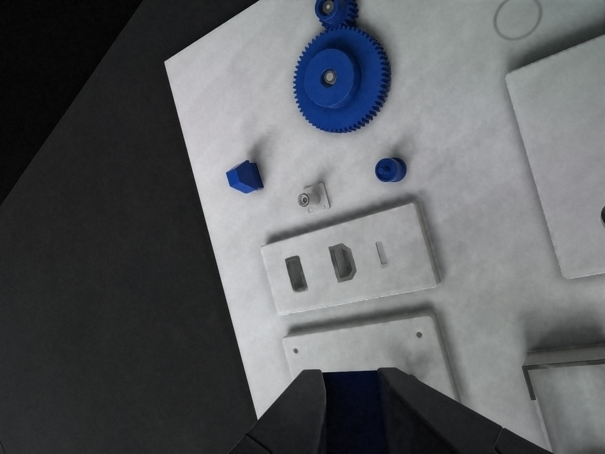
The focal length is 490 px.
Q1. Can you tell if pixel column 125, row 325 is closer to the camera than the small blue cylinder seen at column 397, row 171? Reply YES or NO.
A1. NO

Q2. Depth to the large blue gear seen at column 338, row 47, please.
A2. 29.3 cm

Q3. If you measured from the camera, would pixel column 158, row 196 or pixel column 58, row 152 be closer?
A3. pixel column 158, row 196

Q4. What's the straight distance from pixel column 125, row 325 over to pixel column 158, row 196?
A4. 13.2 cm

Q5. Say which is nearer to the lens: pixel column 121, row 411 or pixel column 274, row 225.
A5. pixel column 274, row 225

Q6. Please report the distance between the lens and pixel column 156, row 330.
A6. 43.5 cm

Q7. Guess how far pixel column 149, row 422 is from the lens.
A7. 45.4 cm

